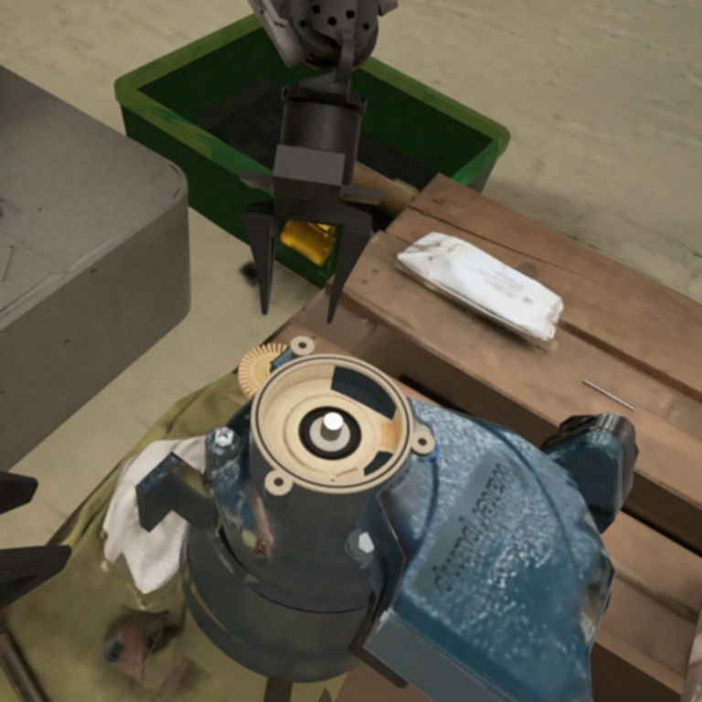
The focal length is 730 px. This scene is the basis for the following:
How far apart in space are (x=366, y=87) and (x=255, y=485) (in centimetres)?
95.9

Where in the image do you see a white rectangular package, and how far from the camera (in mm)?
[517, 289], 647 mm

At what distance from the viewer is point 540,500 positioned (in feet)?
1.100

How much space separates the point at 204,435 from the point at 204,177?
0.591 m

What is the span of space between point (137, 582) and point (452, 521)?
22.8 centimetres

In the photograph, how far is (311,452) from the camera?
0.346 m

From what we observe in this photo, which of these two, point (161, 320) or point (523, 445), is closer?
point (523, 445)

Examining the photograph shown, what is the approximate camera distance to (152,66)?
3.413ft

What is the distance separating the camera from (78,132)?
0.793m

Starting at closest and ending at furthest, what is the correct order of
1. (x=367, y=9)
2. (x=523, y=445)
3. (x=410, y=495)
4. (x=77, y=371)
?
(x=410, y=495) < (x=523, y=445) < (x=367, y=9) < (x=77, y=371)

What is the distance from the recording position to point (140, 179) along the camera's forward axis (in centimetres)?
76.1

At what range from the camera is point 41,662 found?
42.3 cm

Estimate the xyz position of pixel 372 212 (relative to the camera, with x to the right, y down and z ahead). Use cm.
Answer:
(3.1, -20.3, 106.4)

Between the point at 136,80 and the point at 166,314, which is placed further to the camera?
the point at 136,80

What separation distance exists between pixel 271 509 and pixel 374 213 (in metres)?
0.790

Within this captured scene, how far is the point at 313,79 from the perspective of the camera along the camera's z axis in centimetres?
49.9

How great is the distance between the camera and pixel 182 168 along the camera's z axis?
3.407 ft

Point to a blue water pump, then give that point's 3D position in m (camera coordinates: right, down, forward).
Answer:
(377, 519), at (0.012, 0.075, 0.324)

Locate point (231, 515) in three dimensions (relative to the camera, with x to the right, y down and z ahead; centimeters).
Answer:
(-5.7, 7.9, 35.0)
